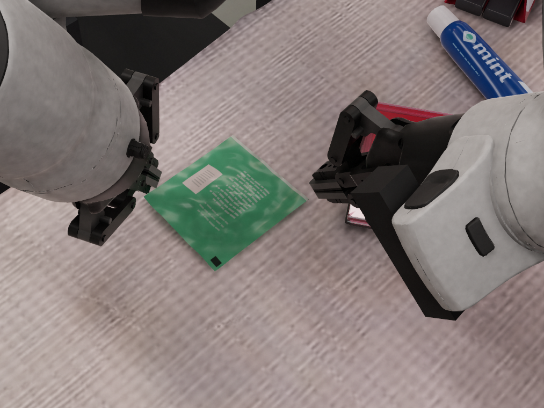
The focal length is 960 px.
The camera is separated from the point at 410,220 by 49.5 cm.
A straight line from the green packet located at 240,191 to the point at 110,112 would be 26.4 cm long.
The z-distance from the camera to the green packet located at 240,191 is 77.5 cm.
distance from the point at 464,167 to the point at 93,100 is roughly 19.7 cm
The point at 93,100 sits 49.7 cm from the camera.
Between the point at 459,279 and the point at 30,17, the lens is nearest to the point at 30,17.
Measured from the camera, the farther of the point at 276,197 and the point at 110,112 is the point at 276,197.
